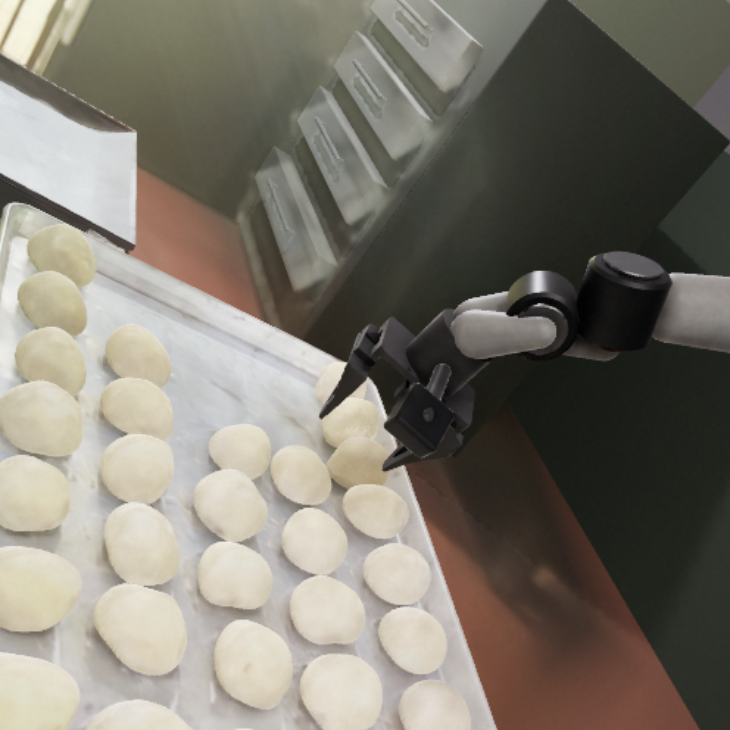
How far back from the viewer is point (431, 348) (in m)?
0.783

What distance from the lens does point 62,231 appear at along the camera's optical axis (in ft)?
3.116

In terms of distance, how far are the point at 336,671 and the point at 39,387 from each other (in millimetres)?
312

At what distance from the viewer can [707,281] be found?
2.488 feet

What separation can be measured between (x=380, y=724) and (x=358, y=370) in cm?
28.7

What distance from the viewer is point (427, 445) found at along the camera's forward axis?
72.1 centimetres

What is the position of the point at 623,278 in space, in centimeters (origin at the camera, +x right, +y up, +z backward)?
(19.0, 6.0, -73.0)

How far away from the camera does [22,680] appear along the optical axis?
494mm

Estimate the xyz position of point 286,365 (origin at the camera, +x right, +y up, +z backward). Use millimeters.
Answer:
(-94, -4, -1136)

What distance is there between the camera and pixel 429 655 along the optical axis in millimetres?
782

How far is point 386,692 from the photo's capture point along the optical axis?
2.473 feet

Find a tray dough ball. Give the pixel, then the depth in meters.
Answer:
(24, 424), 0.708 meters

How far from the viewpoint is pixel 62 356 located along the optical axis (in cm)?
79.1
